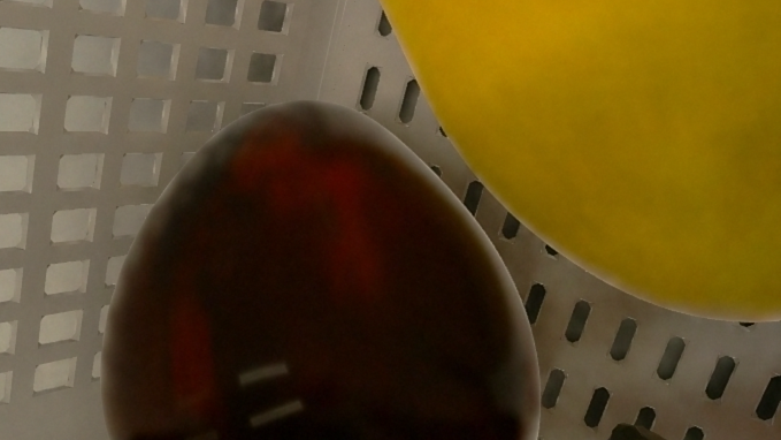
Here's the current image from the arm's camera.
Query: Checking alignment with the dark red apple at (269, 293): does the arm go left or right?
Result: For the dark red apple at (269, 293), it's left.
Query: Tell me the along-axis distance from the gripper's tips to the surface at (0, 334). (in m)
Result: Still 0.095 meters.
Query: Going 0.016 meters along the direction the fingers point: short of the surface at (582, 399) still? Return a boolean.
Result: true
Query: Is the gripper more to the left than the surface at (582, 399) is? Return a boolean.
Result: true
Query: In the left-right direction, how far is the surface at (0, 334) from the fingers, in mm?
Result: It's 102 millimeters to the left.
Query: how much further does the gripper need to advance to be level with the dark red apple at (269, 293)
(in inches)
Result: I'd say 0.3 inches.
